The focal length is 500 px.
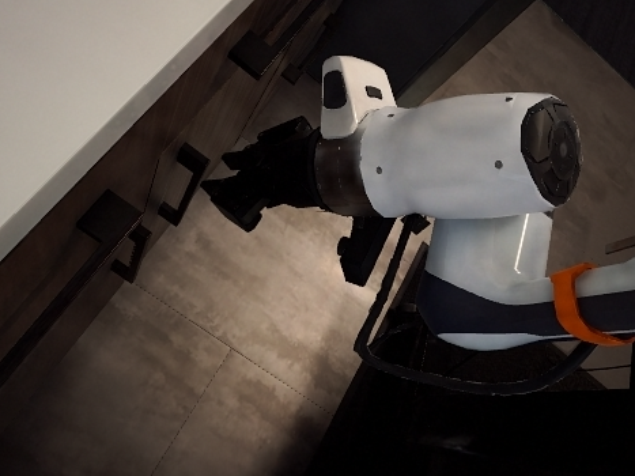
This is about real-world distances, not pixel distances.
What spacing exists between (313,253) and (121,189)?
2.856 feet

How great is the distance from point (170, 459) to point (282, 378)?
28.3 centimetres

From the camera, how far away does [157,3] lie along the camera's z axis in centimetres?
29.5

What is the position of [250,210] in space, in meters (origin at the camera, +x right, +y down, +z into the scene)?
(-0.061, -0.026, 0.459)

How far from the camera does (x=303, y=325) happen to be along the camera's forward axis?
3.935 feet

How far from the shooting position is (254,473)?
1058 millimetres

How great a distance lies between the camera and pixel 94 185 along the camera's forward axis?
0.326 meters

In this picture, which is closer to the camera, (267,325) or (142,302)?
(142,302)

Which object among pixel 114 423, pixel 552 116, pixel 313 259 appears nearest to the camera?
pixel 552 116

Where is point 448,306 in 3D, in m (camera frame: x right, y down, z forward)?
(0.099, 0.052, 0.378)

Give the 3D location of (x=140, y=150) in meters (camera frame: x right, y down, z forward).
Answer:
(-0.133, -0.066, 0.378)

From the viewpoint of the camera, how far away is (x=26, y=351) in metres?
0.315

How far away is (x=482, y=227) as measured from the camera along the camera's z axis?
38.3cm

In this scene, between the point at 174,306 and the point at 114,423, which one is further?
the point at 174,306

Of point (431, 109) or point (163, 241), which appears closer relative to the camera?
point (431, 109)

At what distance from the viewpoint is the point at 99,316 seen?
1.028 meters

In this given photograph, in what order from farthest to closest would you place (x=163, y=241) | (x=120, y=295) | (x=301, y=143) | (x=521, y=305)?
(x=163, y=241), (x=120, y=295), (x=301, y=143), (x=521, y=305)

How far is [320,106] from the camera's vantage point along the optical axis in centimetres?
141.0

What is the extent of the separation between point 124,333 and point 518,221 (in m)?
0.885

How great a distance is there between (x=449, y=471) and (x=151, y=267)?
2.868ft

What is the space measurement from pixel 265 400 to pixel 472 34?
924 mm

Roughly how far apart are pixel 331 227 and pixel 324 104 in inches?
35.97

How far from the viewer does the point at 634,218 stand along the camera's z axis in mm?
1840
